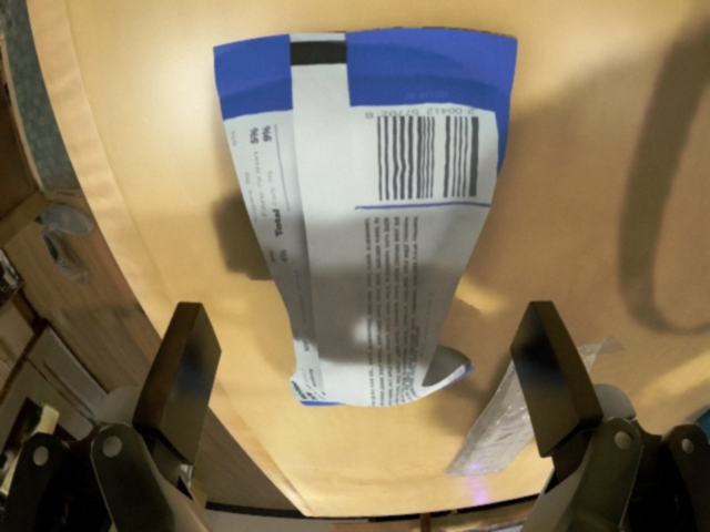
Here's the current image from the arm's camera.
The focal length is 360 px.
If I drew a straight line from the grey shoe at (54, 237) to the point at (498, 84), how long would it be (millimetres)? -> 1398 mm or so.
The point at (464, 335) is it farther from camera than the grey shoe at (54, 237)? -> No
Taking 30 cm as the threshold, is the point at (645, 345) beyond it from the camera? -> No
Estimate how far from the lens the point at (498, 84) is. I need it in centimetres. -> Roughly 7.6 cm.
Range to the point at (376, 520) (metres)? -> Somewhere near 0.483 m.
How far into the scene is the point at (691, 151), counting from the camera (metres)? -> It's about 0.085 m away.
